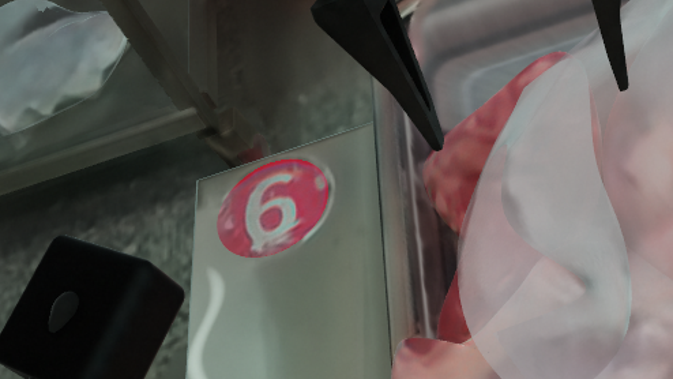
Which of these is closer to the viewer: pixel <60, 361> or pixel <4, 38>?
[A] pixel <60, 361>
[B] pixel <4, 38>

A

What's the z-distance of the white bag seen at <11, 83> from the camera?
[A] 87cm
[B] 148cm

B

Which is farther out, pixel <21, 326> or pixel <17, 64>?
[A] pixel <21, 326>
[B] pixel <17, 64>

B

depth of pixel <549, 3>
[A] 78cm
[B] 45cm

A

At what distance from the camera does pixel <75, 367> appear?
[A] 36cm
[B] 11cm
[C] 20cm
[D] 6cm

A

